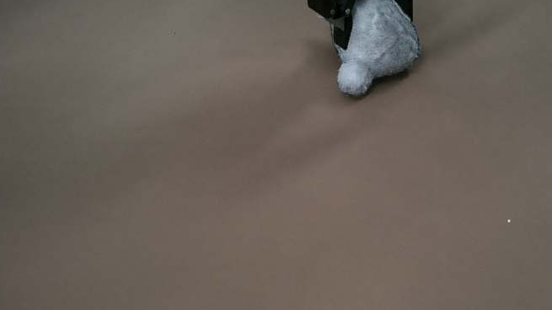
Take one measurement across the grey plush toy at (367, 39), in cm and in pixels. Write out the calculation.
Real span ≈ 7.6 cm
Edges: (338, 57), (408, 15)
Span in pixels = √((408 - 338)² + (57 - 15)²) = 82 px
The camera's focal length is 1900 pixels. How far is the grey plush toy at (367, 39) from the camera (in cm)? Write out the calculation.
Distance = focal length · real span / span in pixels = 1900 · 7.6 / 82 = 176.1 cm
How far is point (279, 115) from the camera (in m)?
1.758
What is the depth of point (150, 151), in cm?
171.8
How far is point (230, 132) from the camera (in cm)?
173.8
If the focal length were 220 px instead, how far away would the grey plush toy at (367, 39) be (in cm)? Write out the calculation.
Distance = focal length · real span / span in pixels = 220 · 7.6 / 82 = 20.4 cm
